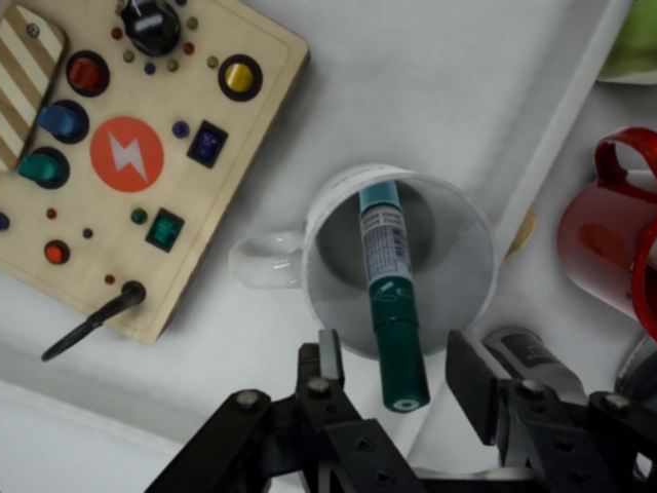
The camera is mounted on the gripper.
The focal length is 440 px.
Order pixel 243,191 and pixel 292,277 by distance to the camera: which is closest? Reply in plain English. Pixel 292,277.
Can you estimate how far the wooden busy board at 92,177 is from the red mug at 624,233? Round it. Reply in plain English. Just about 27 cm.
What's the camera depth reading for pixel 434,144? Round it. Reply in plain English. The depth is 27 cm.
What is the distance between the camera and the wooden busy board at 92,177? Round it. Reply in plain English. Roughly 24 cm from the viewpoint.
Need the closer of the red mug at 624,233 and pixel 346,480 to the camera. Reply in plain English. Pretty sure it's pixel 346,480.
